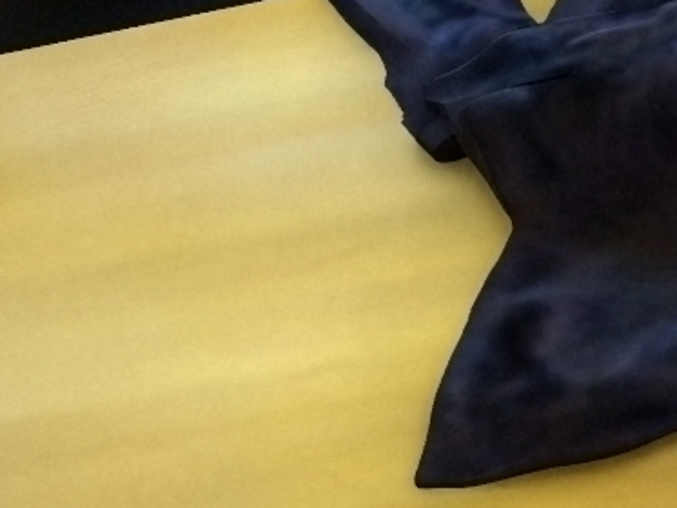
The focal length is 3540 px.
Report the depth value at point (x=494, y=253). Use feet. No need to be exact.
Roughly 8 feet.
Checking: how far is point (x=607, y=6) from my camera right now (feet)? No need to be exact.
8 feet, roughly.
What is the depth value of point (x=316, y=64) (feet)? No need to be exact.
Its depth is about 9 feet.
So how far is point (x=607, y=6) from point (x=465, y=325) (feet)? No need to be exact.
About 1 foot.
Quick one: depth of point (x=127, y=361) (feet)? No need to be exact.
Point (x=127, y=361) sits about 8 feet away.
